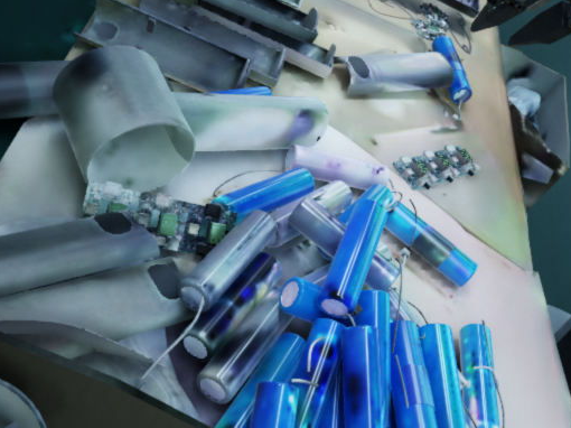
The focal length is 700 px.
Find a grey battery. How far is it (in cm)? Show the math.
Location: (252, 351)
Endpoints: (233, 332), (263, 357)
Size in the image = sqrt((263 - 233)**2 + (357 - 332)**2) = 39 px
Physical size ~ 1.8 cm
Distance = focal length * physical size / size in the image = 700 * 1.8 / 39 = 32.3 cm
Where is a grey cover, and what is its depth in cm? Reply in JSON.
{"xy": [59, 261], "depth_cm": 29.1}
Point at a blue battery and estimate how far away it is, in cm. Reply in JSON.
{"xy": [447, 48], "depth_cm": 58.0}
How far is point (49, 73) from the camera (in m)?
0.368
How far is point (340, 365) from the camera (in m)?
0.335
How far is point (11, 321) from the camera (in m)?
0.251
